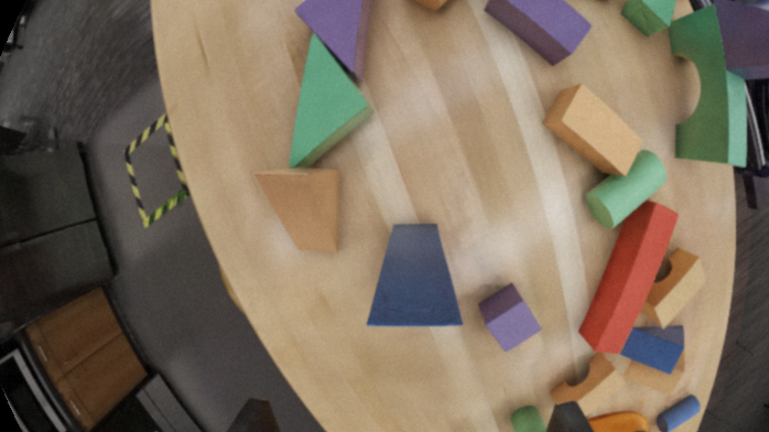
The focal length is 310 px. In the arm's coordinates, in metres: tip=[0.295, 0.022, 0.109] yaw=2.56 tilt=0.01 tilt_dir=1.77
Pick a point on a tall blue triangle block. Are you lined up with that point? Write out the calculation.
Tall blue triangle block: at (417, 289)
Where the gripper would land: (414, 316)
Error right in the picture ≈ 0.002 m
Error up in the picture ≈ 0.018 m
Picture right, in the arm's axes = (cos(yaw), sin(yaw)) = (cos(2.56), sin(2.56)) = (-0.836, 0.549)
Picture up, in the arm's axes = (-sin(yaw), cos(yaw)) = (-0.549, -0.836)
Move = error right × picture right + error up × picture up = 0.002 × (-0.836, 0.549) + 0.018 × (-0.549, -0.836) = (-0.012, -0.014) m
New position = tip + move = (0.295, 0.022) + (-0.012, -0.014) = (0.283, 0.008) m
Length of the move = √((-0.012)² + (-0.014)²) = 0.018 m
Lined up (within 0.02 m)? 0.018 < 0.02, so yes
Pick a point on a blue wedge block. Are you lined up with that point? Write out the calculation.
Blue wedge block: at (646, 339)
Where the gripper would land: (414, 316)
Error right in the picture ≈ 0.260 m
Error up in the picture ≈ -0.113 m
Picture right, in the arm's axes = (cos(yaw), sin(yaw)) = (cos(2.56), sin(2.56)) = (-0.836, 0.549)
Picture up, in the arm's axes = (-sin(yaw), cos(yaw)) = (-0.549, -0.836)
Move = error right × picture right + error up × picture up = 0.260 × (-0.836, 0.549) + (-0.113) × (-0.549, -0.836) = (-0.155, 0.237) m
New position = tip + move = (0.295, 0.022) + (-0.155, 0.237) = (0.140, 0.259) m
Length of the move = √((-0.155)² + 0.237²) = 0.283 m
Lined up (within 0.02 m)? 0.283 ≥ 0.02, so no
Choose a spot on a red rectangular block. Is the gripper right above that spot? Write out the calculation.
Red rectangular block: at (614, 330)
Where the gripper would land: (414, 316)
Error right in the picture ≈ 0.186 m
Error up in the picture ≈ -0.075 m
Picture right, in the arm's axes = (cos(yaw), sin(yaw)) = (cos(2.56), sin(2.56)) = (-0.836, 0.549)
Picture up, in the arm's axes = (-sin(yaw), cos(yaw)) = (-0.549, -0.836)
Move = error right × picture right + error up × picture up = 0.186 × (-0.836, 0.549) + (-0.075) × (-0.549, -0.836) = (-0.114, 0.165) m
New position = tip + move = (0.295, 0.022) + (-0.114, 0.165) = (0.181, 0.187) m
Length of the move = √((-0.114)² + 0.165²) = 0.201 m
Lined up (within 0.02 m)? 0.201 ≥ 0.02, so no
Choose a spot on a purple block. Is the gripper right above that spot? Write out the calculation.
Purple block: at (513, 312)
Where the gripper would land: (414, 316)
Error right in the picture ≈ 0.078 m
Error up in the picture ≈ -0.044 m
Picture right, in the arm's axes = (cos(yaw), sin(yaw)) = (cos(2.56), sin(2.56)) = (-0.836, 0.549)
Picture up, in the arm's axes = (-sin(yaw), cos(yaw)) = (-0.549, -0.836)
Move = error right × picture right + error up × picture up = 0.078 × (-0.836, 0.549) + (-0.044) × (-0.549, -0.836) = (-0.041, 0.080) m
New position = tip + move = (0.295, 0.022) + (-0.041, 0.080) = (0.254, 0.102) m
Length of the move = √((-0.041)² + 0.080²) = 0.090 m
Lined up (within 0.02 m)? 0.090 ≥ 0.02, so no
